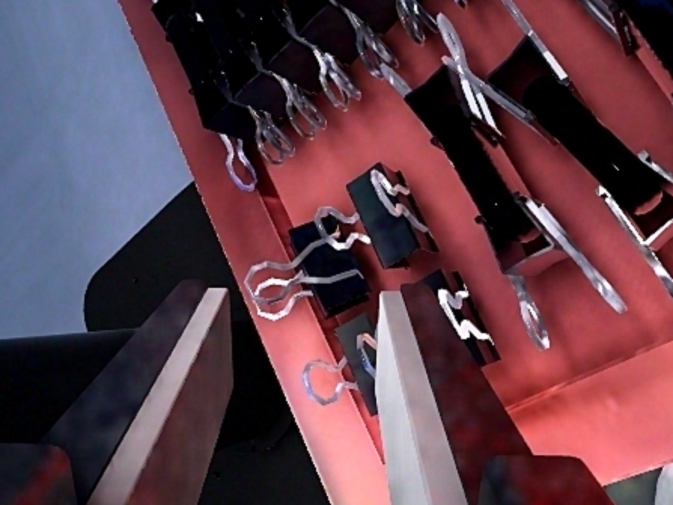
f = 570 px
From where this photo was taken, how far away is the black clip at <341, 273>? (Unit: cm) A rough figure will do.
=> 20 cm
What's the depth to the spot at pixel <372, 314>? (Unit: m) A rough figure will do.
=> 0.19 m
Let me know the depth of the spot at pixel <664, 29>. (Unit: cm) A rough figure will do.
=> 13 cm
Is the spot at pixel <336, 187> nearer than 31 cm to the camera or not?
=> yes
